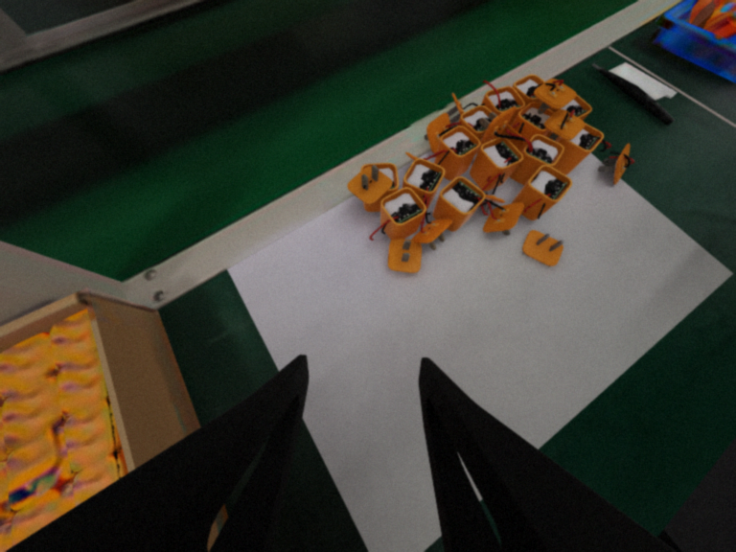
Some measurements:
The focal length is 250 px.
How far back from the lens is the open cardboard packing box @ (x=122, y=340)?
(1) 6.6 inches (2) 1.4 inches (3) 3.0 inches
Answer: 1
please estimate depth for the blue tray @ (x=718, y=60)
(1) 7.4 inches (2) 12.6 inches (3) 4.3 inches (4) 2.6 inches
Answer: 2
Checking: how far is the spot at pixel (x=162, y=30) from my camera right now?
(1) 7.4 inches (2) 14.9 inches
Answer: 2
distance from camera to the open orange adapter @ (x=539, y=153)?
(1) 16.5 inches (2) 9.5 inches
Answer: 2
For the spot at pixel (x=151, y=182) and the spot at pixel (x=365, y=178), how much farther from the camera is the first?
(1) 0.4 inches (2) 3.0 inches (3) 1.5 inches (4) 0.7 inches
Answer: 2
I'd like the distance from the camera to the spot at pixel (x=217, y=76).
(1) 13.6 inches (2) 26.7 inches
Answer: 1
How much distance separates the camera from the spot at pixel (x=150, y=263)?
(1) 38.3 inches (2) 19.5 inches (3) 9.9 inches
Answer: 3
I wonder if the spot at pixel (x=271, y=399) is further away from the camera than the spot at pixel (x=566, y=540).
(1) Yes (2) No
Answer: 1
